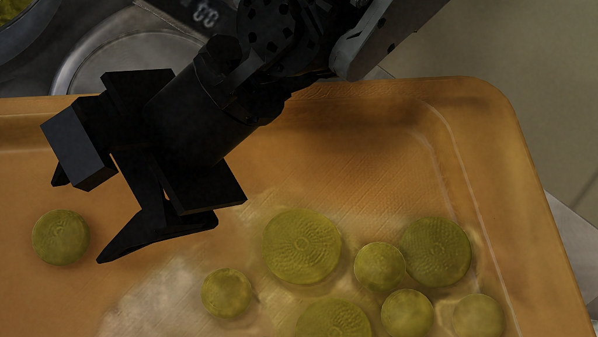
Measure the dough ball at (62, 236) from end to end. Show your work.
Actual size ≈ 3.9 cm
Opposite edges: (32, 246), (89, 228)
Size in pixels = √((89 - 32)² + (246 - 228)²) = 60 px
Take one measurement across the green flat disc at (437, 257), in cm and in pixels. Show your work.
Actual size ≈ 5.0 cm
Opposite edges: (425, 217), (447, 286)
Size in pixels = √((447 - 425)² + (286 - 217)²) = 72 px
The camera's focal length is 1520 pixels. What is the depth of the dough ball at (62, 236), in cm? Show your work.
Depth = focal length × actual size / size in pixels = 1520 × 3.9 / 60 = 98.8 cm
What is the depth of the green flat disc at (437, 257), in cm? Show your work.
Depth = focal length × actual size / size in pixels = 1520 × 5.0 / 72 = 105.6 cm
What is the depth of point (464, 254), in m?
1.031
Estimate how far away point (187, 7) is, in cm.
122.4
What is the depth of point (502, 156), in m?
1.044
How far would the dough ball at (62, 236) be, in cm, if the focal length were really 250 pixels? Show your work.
Depth = focal length × actual size / size in pixels = 250 × 3.9 / 60 = 16.2 cm
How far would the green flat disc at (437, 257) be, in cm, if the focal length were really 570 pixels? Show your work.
Depth = focal length × actual size / size in pixels = 570 × 5.0 / 72 = 39.6 cm
